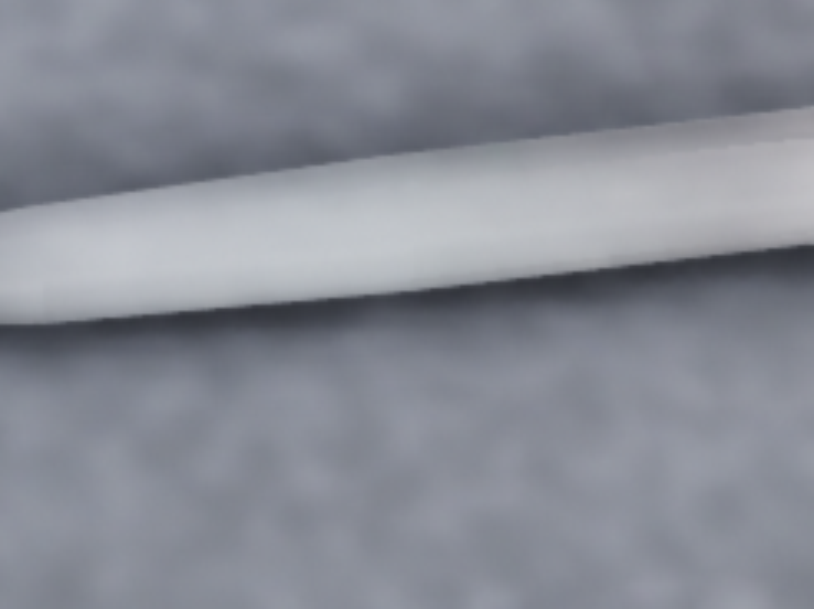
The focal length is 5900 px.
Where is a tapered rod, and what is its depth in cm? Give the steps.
Position in the image: (233, 239)
Opposite edges: (350, 162), (365, 294)
Span in pixels = sqrt((365 - 350)**2 + (294 - 162)**2) = 133 px
Physical span ~ 1.2 cm
Depth = focal length * physical span / span in pixels = 5900 * 1.2 / 133 = 53.2 cm
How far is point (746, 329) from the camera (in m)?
0.53
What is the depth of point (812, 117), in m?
0.53
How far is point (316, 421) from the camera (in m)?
0.52
